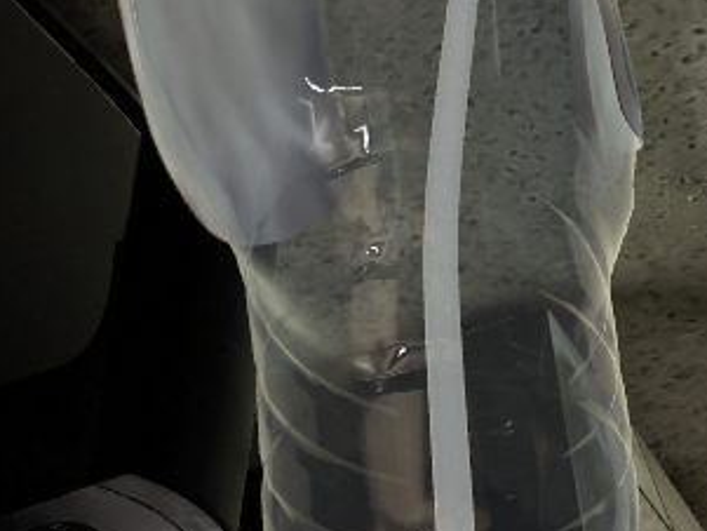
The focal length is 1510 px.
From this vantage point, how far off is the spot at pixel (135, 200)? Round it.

About 27 cm.

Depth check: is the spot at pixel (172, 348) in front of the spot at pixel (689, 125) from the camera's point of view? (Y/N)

Y.

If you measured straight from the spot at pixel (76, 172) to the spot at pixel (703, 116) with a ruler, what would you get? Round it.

About 18 cm.

